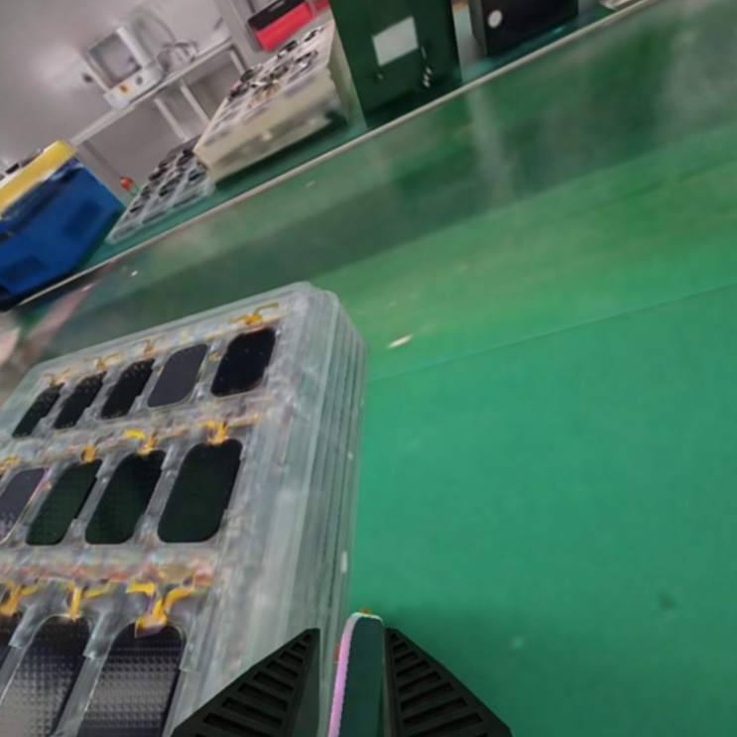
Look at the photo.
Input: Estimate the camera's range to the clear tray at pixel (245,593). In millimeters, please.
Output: approximately 122 millimeters
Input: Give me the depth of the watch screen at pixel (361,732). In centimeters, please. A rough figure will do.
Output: approximately 13 centimeters
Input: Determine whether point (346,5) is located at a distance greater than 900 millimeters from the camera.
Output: no
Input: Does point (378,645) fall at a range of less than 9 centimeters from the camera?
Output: no
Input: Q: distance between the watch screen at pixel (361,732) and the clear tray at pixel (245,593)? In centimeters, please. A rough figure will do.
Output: approximately 6 centimeters
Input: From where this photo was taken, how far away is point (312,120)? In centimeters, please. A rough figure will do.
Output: approximately 54 centimeters
